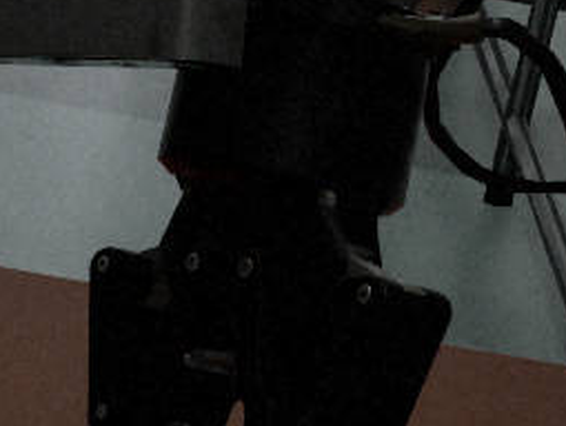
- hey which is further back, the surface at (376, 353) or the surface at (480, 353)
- The surface at (480, 353).
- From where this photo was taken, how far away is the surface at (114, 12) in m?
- About 0.641 m.
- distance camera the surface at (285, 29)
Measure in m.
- About 0.687 m.
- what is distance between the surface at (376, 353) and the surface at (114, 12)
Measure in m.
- About 0.117 m.
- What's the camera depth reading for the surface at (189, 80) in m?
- About 0.702 m.
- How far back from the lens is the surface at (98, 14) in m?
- About 0.646 m.
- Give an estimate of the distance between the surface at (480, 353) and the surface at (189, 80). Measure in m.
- About 0.867 m.
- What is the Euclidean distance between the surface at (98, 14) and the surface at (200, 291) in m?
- About 0.105 m.
